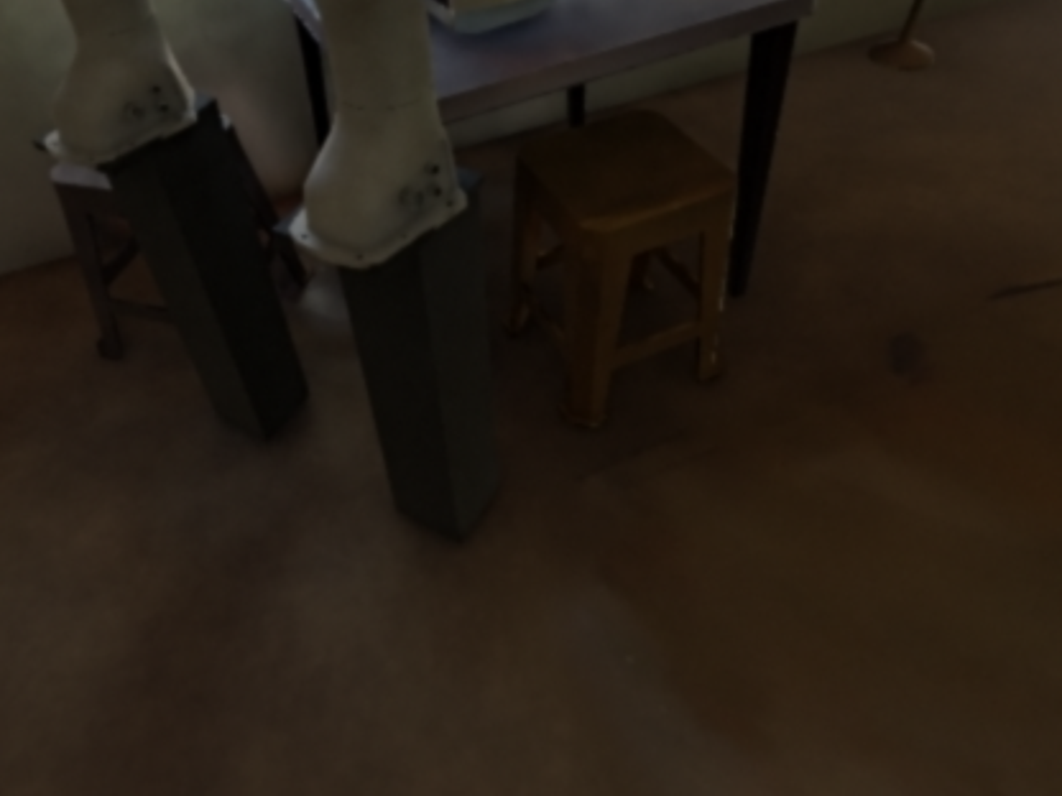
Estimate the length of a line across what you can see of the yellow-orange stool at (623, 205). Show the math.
True span ~ 49.4 cm
Endpoints: (612, 369), (631, 109)
Span in the image = sqrt((631 - 612)**2 + (369 - 109)**2) = 261 px
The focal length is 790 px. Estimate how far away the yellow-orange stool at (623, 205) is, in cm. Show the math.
Depth = focal length * true span / span in the image = 790 * 49.4 / 261 = 149.5 cm
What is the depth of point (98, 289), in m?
1.681
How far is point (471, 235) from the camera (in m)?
1.031
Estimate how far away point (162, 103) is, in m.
1.103
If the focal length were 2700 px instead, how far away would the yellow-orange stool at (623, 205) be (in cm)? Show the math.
Depth = focal length * true span / span in the image = 2700 * 49.4 / 261 = 511.0 cm
